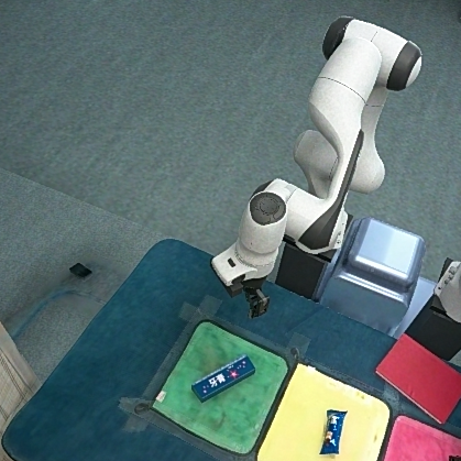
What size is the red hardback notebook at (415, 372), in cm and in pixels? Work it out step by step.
Actual size ≈ 21.9 cm
Edges: (389, 352), (456, 404)
Size in the image = √((456 - 389)² + (404 - 352)²) = 85 px
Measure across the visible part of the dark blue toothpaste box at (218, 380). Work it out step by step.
Actual size ≈ 16.6 cm
Edges: (194, 394), (251, 362)
Size in the image = √((251 - 194)² + (394 - 362)²) = 65 px
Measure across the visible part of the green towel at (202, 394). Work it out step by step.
Actual size ≈ 28.2 cm
Edges: (158, 369), (252, 423)
Size in the image = √((252 - 158)² + (423 - 369)²) = 108 px
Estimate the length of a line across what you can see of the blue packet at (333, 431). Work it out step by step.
Actual size ≈ 10.7 cm
Edges: (329, 454), (337, 410)
Size in the image = √((337 - 329)² + (454 - 410)²) = 45 px
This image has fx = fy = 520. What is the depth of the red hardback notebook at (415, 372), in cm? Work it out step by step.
Distance = focal length × actual size / size in the image = 520 × 21.9 / 85 = 134.0 cm
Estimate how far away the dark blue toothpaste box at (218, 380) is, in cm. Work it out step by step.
Distance = focal length × actual size / size in the image = 520 × 16.6 / 65 = 132.8 cm
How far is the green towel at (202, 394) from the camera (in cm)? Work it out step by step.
Distance = focal length × actual size / size in the image = 520 × 28.2 / 108 = 135.8 cm
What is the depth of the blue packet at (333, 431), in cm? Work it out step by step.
Distance = focal length × actual size / size in the image = 520 × 10.7 / 45 = 123.6 cm
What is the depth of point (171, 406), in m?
1.29
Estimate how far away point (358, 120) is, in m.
1.02
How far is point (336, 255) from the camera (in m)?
2.19
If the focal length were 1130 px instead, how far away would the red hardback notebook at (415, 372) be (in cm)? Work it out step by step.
Distance = focal length × actual size / size in the image = 1130 × 21.9 / 85 = 291.1 cm
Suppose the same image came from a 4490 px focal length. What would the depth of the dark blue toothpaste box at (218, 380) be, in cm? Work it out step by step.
Distance = focal length × actual size / size in the image = 4490 × 16.6 / 65 = 1146.7 cm
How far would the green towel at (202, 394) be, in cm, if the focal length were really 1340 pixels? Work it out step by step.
Distance = focal length × actual size / size in the image = 1340 × 28.2 / 108 = 349.9 cm
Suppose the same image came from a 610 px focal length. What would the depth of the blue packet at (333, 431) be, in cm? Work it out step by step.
Distance = focal length × actual size / size in the image = 610 × 10.7 / 45 = 145.0 cm
